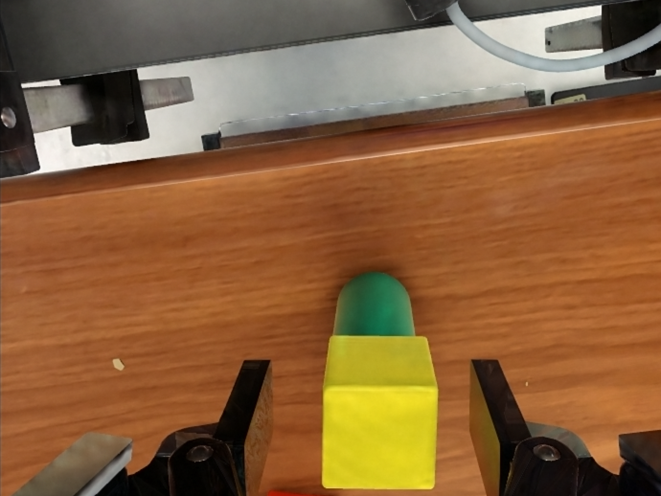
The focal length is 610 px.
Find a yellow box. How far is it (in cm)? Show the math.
Location: (396, 403)
Edges: (322, 411), (437, 413)
Size in the image = sqrt((437 - 322)**2 + (413 - 411)**2) = 115 px
Physical size ~ 2.9 cm
Distance = focal length * physical size / size in the image = 610 * 2.9 / 115 = 15.4 cm
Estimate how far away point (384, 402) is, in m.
0.153
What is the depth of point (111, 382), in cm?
25.1
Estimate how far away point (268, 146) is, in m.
0.243
